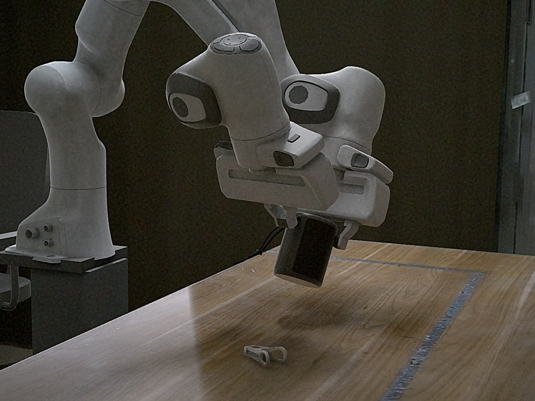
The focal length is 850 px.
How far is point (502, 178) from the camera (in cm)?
307.1
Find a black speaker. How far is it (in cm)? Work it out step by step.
Pixel: (299, 244)
Edge pixels: (295, 283), (315, 215)
Size in the image = √((315 − 295)² + (283 − 215)²) = 71 px
True size ≈ 11.5 cm
Depth = focal length × true size / size in the image = 850 × 11.5 / 71 = 137.7 cm
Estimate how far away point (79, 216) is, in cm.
166.3
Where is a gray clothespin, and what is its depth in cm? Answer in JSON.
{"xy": [253, 352], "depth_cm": 112.5}
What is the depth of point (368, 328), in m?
1.280
